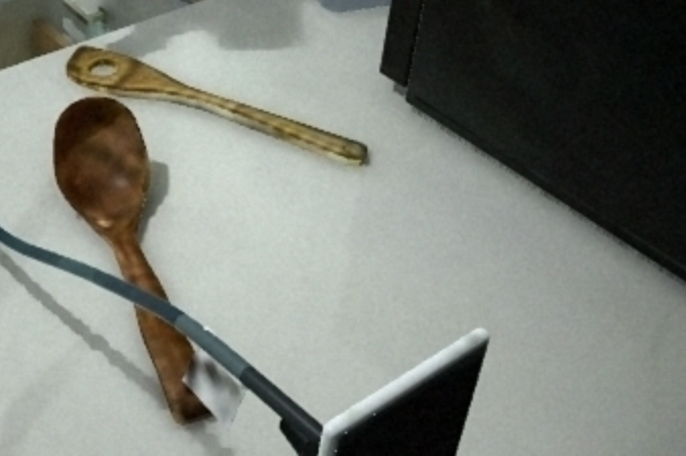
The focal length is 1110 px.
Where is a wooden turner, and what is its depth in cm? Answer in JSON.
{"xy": [165, 88], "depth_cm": 101.1}
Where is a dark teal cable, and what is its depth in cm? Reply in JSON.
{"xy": [218, 390], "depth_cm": 49.6}
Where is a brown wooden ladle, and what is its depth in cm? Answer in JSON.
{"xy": [108, 203], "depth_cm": 88.8}
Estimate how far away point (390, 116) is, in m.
1.007
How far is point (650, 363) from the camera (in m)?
0.781
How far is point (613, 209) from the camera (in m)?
0.867
